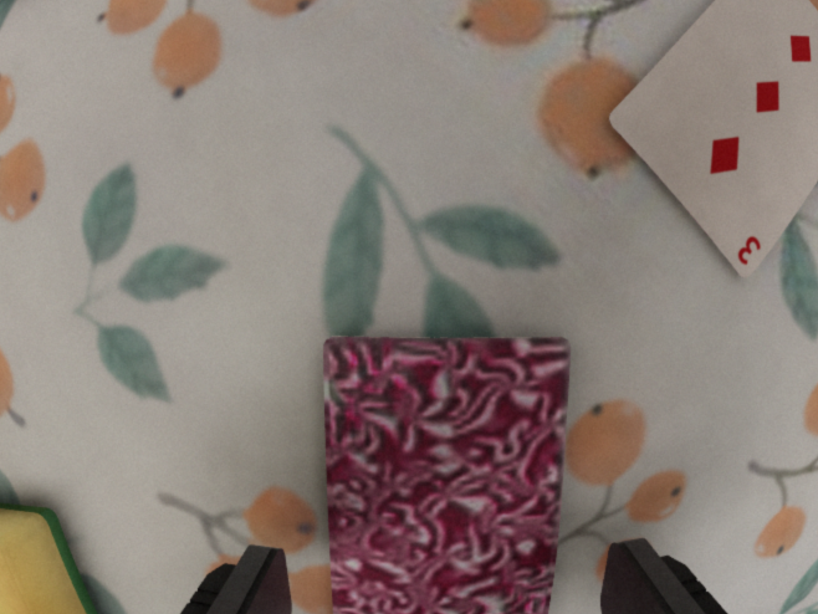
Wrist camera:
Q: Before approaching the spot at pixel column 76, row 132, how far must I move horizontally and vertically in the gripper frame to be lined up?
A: left by 100 mm, up by 104 mm
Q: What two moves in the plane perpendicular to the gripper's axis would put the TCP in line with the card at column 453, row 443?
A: right by 1 mm, up by 28 mm
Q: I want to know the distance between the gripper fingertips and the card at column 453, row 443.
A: about 33 mm
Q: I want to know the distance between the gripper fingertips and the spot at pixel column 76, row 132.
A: about 145 mm
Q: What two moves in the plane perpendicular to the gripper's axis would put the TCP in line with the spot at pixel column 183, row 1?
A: left by 69 mm, up by 138 mm
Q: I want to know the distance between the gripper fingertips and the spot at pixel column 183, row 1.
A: about 156 mm
